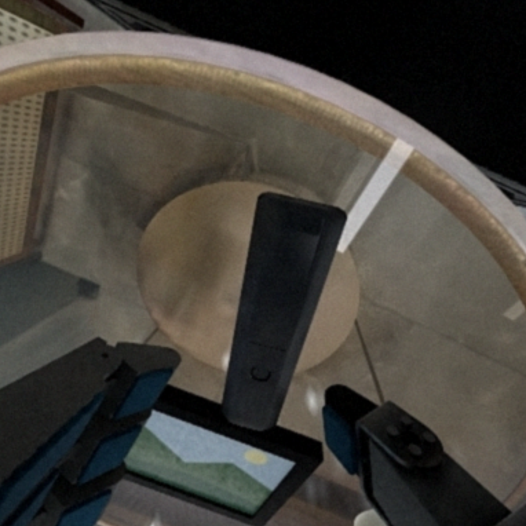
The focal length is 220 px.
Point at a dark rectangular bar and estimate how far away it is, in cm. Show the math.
Position in the image: (270, 362)
Edges: (238, 305), (312, 321)
Size in pixels = √((312 − 238)² + (321 − 305)²) = 76 px
Real size ≈ 4.4 cm
Depth = focal length × real size ÷ size in pixels = 220 × 4.4 ÷ 76 = 12.7 cm
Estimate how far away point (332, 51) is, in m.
0.164
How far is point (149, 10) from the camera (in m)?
0.169
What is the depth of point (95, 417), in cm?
10.3
